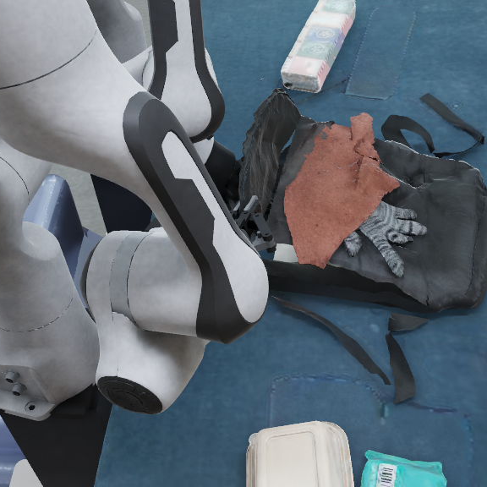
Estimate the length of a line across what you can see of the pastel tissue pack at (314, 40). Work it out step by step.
True span: about 8.4 cm
Edge pixels: (299, 33), (338, 52)
Span in pixels = sqrt((338 - 299)^2 + (52 - 33)^2) = 43 px
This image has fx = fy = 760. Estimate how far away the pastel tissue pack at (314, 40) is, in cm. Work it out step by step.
Depth = focal length * true span / span in pixels = 760 * 8.4 / 43 = 148.5 cm
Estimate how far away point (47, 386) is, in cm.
96.0
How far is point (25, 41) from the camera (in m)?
0.52
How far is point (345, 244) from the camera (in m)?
1.03
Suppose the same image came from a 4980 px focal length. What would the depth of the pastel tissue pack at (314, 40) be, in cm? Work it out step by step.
Depth = focal length * true span / span in pixels = 4980 * 8.4 / 43 = 972.8 cm
